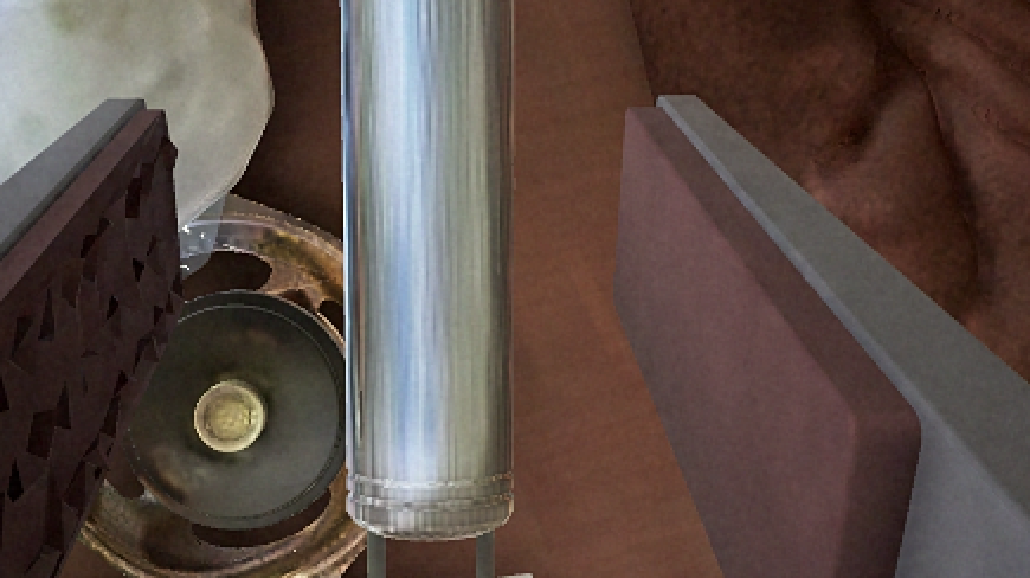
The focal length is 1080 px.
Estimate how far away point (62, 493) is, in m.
0.067
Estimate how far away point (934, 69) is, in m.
0.223
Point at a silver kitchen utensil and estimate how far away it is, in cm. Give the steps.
Location: (422, 441)
Opposite edges: (343, 176), (513, 176)
Apparent size = 513 - 343 = 170 px
Actual size ≈ 1.7 cm
Depth = focal length * actual size / apparent size = 1080 * 1.7 / 170 = 10.8 cm
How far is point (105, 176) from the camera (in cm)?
7.7
